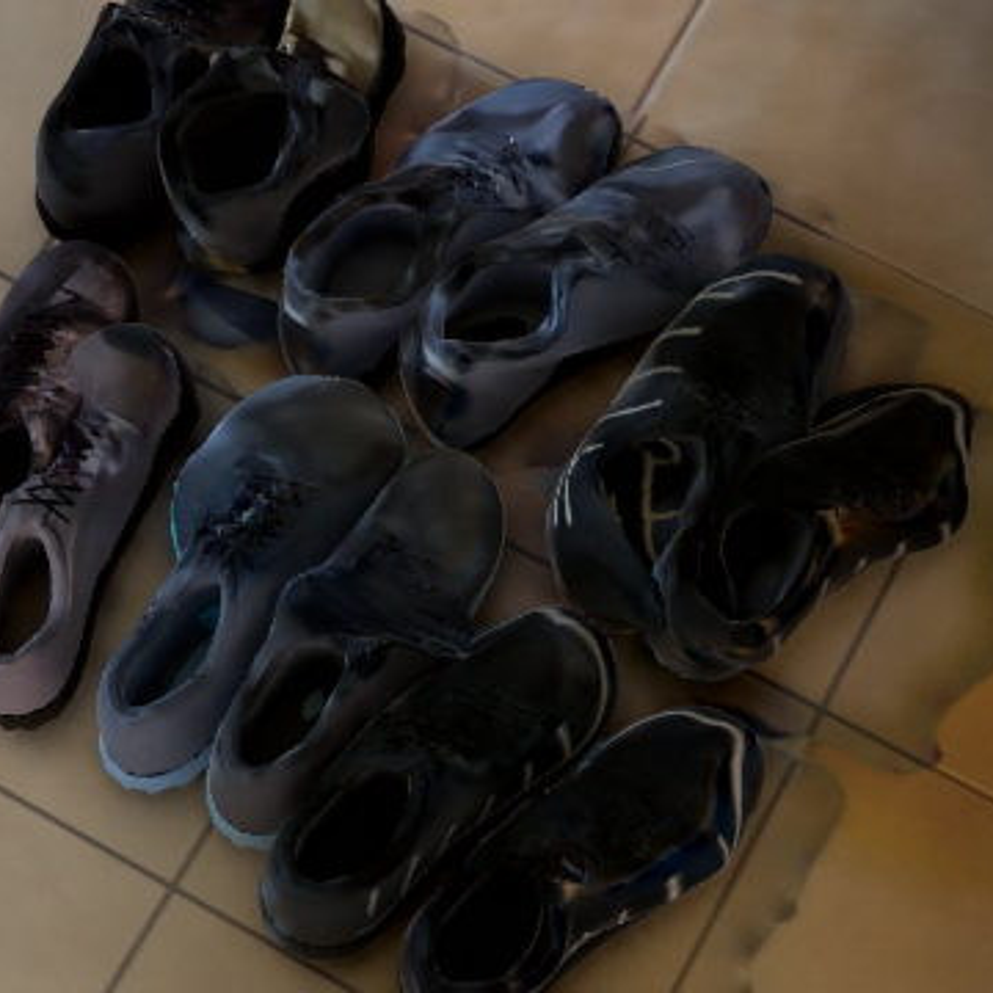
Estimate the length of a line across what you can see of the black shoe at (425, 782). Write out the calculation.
Real span: about 27.2 cm
Endpoints: (264, 926), (600, 629)
Span in the image = sqrt((600 - 264)^2 + (926 - 629)^2) = 448 px
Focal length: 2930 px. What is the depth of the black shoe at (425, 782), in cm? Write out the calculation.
Depth = focal length * real span / span in the image = 2930 * 27.2 / 448 = 177.9 cm
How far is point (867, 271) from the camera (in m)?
1.94
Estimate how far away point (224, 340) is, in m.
1.93
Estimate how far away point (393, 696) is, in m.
1.77
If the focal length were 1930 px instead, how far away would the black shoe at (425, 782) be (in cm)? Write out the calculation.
Depth = focal length * real span / span in the image = 1930 * 27.2 / 448 = 117.2 cm
